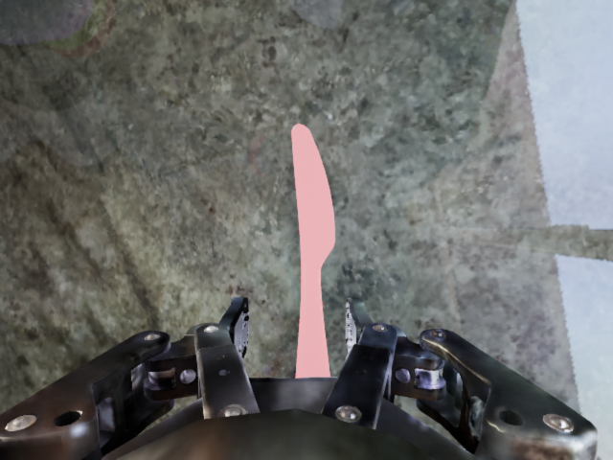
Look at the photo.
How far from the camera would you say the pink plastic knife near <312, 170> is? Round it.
0.22 meters

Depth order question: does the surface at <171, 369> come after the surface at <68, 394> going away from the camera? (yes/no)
Yes

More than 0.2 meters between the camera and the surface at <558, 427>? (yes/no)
No

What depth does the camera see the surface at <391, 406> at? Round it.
0.10 meters

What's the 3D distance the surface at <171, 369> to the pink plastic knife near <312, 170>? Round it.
0.13 meters

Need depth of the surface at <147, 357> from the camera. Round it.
0.13 meters

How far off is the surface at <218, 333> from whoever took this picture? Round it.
0.14 meters

